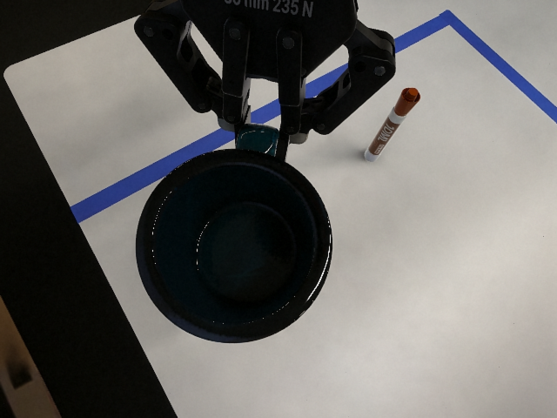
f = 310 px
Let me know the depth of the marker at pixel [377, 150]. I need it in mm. 379 millimeters.
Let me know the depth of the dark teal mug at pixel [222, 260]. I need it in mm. 240 millimeters.
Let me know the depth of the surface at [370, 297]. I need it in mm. 346 millimeters.
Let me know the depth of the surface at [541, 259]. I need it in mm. 374 millimeters.
